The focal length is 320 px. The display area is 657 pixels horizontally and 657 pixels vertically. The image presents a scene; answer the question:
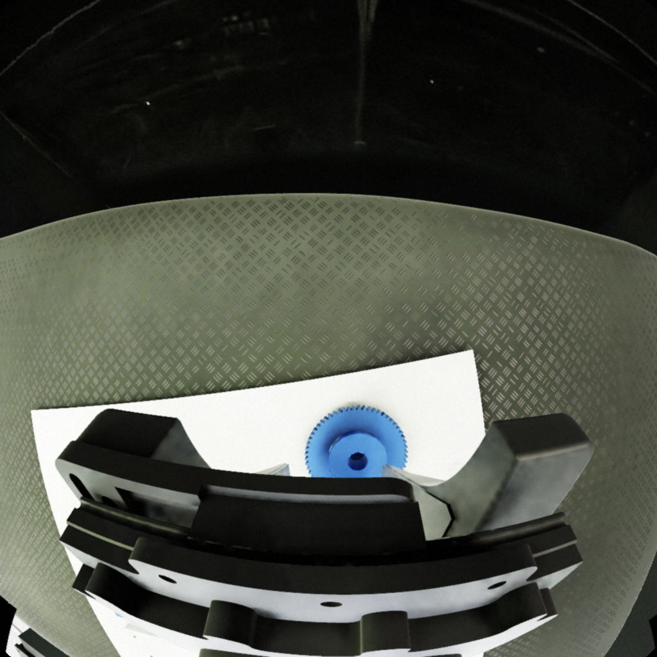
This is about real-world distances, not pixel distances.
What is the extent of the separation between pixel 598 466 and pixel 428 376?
191 millimetres

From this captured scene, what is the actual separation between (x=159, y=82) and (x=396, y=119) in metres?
0.538

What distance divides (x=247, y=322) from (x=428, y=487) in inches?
6.38

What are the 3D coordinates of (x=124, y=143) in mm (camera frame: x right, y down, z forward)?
(-491, -445, 554)

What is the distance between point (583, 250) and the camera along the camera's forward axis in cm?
20.9

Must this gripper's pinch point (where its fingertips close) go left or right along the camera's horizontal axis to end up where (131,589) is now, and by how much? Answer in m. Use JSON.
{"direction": "left", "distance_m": 0.033}

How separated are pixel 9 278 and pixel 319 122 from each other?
70.1 centimetres

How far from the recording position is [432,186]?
2.892 feet

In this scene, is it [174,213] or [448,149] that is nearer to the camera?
[174,213]

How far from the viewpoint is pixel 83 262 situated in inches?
8.78

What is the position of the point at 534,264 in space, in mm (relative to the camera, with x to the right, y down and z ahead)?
(163, -50, 209)

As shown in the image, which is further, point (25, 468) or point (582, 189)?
point (582, 189)

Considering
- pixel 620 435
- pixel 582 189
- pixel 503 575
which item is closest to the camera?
pixel 503 575

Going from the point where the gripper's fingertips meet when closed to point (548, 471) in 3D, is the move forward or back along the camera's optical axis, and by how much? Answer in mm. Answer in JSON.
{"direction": "back", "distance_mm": 109}

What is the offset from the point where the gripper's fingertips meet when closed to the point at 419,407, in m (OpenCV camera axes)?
(0.054, -0.023, 0.040)

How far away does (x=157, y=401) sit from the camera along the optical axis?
196 millimetres

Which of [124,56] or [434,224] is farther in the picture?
[124,56]

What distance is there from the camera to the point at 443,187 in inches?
34.57

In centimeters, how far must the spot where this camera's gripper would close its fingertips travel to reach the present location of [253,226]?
17.4

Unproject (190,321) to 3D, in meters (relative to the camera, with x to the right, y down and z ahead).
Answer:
(-0.099, -0.005, 0.211)

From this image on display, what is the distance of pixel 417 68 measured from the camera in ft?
1.523

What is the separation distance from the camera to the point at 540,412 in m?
0.193

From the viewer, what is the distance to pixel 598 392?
0.629ft

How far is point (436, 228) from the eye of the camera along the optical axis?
0.704ft

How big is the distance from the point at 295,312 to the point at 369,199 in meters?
0.101

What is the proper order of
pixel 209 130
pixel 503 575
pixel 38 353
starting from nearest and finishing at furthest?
pixel 503 575
pixel 38 353
pixel 209 130

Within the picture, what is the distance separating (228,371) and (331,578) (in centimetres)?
19.2
